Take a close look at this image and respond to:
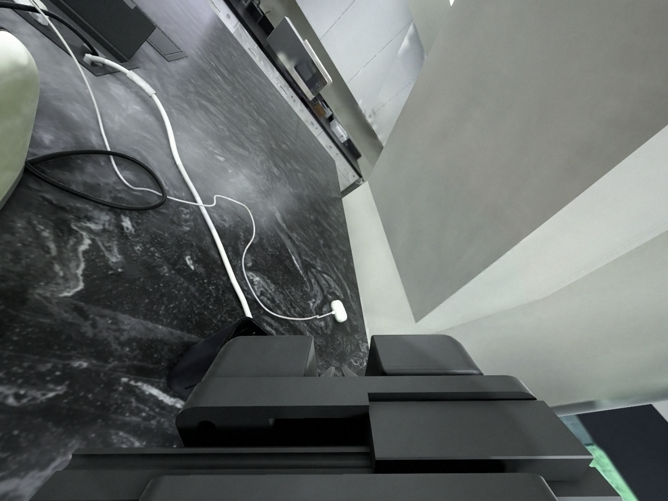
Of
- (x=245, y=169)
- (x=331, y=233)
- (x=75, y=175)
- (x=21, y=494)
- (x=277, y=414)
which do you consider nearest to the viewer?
(x=277, y=414)

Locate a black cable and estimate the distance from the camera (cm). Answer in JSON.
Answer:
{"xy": [73, 152], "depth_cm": 27.6}

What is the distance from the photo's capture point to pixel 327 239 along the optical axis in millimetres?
804

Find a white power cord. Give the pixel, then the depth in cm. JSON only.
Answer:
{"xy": [141, 83], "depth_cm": 38.8}

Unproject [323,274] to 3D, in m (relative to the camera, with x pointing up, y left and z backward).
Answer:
(-0.072, 0.031, -0.659)

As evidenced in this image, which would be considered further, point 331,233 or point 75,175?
point 331,233

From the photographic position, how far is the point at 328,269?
697mm

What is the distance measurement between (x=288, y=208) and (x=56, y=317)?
1.727ft

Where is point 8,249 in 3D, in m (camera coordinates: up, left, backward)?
(0.001, 0.308, -0.206)

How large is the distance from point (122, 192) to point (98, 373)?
23.7 centimetres

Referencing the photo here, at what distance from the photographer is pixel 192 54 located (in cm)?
66.2

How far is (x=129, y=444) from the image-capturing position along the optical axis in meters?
0.207

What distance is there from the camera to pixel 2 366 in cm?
17.5

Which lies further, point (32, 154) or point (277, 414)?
point (32, 154)

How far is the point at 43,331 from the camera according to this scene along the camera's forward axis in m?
0.199

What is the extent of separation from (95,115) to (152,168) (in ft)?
0.318

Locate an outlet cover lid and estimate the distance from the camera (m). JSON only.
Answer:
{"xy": [130, 33], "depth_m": 0.427}

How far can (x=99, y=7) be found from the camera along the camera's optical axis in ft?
1.315

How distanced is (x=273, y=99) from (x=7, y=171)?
1.149 meters

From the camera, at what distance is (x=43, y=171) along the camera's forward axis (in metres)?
0.253
